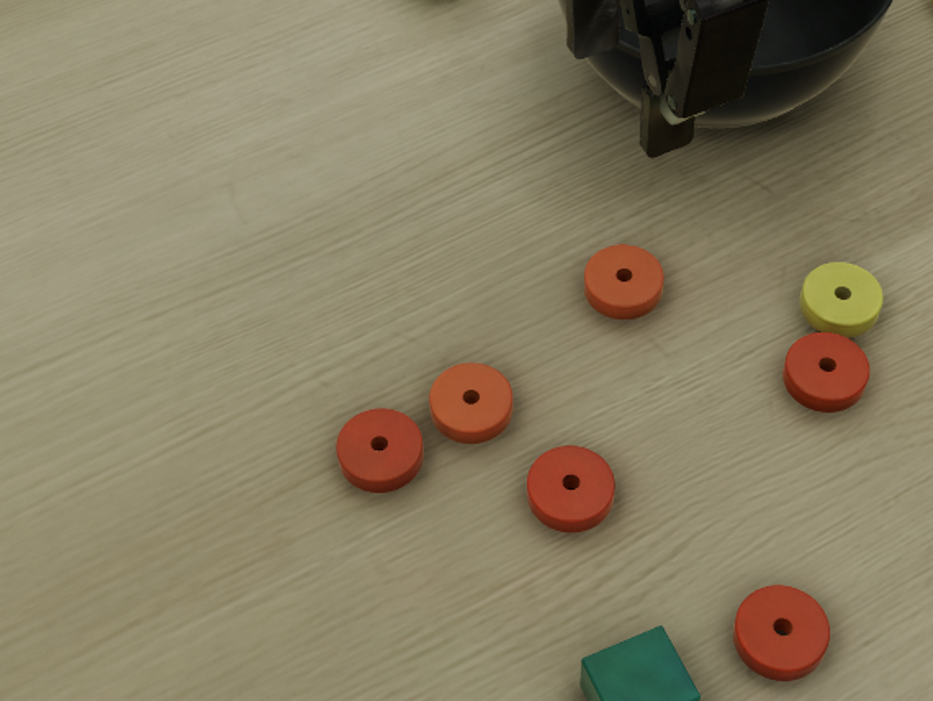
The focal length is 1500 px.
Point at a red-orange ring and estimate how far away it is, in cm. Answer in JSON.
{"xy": [791, 651], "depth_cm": 57.2}
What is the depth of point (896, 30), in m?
0.786
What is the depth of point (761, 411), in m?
0.649
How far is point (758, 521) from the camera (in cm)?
61.7
